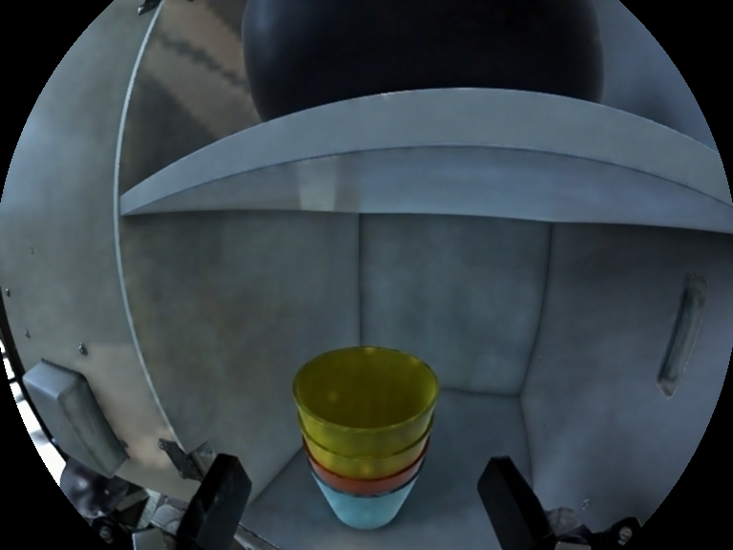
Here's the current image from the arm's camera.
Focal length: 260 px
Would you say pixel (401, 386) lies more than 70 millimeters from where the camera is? Yes.
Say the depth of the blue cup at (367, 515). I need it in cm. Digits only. 11.5
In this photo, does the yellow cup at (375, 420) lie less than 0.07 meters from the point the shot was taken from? No.
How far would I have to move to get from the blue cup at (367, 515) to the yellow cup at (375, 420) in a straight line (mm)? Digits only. 72
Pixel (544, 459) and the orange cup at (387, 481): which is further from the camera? pixel (544, 459)
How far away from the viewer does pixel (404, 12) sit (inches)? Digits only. 1.2
